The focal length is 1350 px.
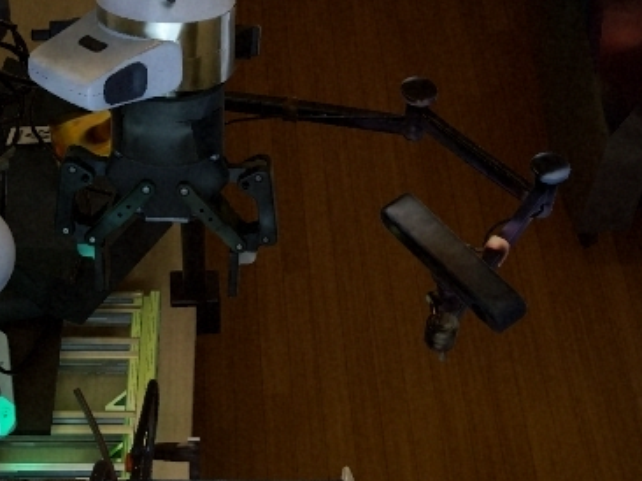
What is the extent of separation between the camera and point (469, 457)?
2.608 metres

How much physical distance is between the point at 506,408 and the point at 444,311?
1.427m

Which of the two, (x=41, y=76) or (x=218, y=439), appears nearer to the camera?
(x=41, y=76)

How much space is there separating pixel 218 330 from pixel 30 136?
0.380 metres

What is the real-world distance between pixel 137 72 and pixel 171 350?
3.501 ft

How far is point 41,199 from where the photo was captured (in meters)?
1.825

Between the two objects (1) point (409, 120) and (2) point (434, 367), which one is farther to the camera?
(2) point (434, 367)

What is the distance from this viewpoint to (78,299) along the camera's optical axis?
1762 mm

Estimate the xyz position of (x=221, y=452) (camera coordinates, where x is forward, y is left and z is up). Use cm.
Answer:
(258.9, 18.9, -40.3)

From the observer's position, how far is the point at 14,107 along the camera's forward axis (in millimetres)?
1935

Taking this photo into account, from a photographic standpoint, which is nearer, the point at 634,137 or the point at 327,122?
the point at 327,122

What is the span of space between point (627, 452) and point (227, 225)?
1878 millimetres

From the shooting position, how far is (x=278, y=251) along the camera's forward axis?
9.580 ft

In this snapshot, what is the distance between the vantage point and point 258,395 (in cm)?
267.6

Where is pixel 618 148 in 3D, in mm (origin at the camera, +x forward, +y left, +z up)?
(2645, -584, 181)

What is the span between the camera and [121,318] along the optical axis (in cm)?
188.0

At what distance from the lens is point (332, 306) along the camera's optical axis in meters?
2.831
